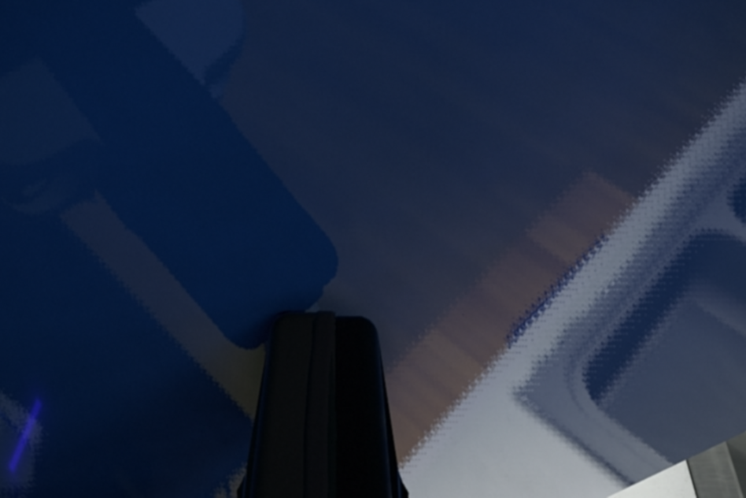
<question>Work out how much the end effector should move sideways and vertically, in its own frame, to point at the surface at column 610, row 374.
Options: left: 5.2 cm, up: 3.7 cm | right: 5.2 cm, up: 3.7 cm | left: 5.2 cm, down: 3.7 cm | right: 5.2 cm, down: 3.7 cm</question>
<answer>right: 5.2 cm, down: 3.7 cm</answer>
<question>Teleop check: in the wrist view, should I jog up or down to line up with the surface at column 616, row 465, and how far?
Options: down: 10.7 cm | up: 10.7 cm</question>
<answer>down: 10.7 cm</answer>
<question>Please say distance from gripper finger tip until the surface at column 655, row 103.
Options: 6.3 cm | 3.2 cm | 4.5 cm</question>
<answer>4.5 cm</answer>
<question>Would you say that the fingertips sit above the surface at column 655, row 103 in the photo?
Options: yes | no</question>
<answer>no</answer>
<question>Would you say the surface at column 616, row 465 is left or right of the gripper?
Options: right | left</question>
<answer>right</answer>
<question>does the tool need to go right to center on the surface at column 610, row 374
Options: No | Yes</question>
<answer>Yes</answer>
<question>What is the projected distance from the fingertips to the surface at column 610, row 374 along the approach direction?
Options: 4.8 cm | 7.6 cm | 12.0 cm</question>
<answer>4.8 cm</answer>
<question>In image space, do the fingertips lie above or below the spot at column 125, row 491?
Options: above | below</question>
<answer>above</answer>
